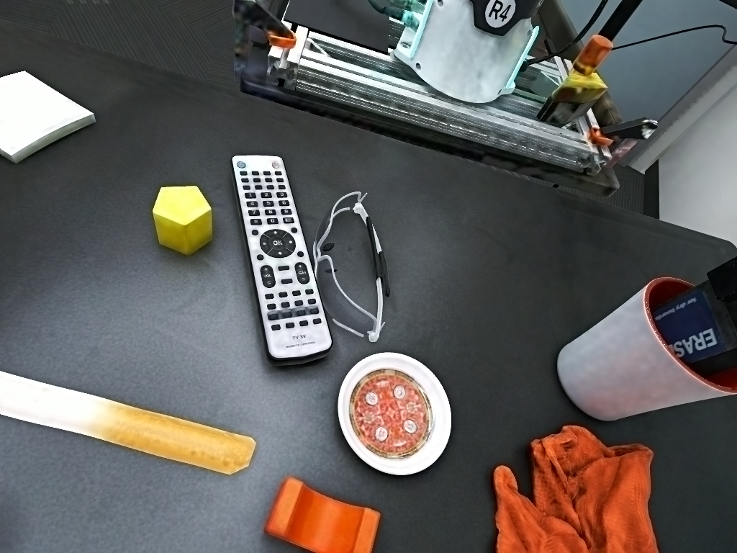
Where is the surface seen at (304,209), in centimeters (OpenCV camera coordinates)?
(-6.2, -6.5, 39.3)

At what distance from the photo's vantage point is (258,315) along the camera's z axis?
0.987 feet

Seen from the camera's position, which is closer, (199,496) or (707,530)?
(199,496)

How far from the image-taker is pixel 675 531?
0.321 m

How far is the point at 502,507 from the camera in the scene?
0.287 meters

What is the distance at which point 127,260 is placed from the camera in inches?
12.37

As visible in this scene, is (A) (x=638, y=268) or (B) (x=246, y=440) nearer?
(B) (x=246, y=440)

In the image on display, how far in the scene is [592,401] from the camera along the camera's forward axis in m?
0.340

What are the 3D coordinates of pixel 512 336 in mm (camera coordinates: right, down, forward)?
(135, 56, 380)

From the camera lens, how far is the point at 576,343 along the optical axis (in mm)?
360

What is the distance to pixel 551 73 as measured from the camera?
706mm

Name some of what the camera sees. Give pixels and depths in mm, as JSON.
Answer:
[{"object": "small dish", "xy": [391, 429], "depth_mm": 296}, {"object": "clear safety glasses", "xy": [365, 320], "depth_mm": 314}, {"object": "remote control", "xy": [287, 295], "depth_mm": 311}, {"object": "yellow pentagon block", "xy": [183, 222], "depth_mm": 300}, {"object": "white mug", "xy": [612, 381], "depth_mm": 315}]

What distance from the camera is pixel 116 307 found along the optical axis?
0.960ft

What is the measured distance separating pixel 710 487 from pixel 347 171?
44.5 centimetres

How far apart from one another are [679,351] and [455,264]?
191mm

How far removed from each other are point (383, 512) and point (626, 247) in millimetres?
438

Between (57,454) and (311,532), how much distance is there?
0.156 metres

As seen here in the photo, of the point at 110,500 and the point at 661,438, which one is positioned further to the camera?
the point at 661,438
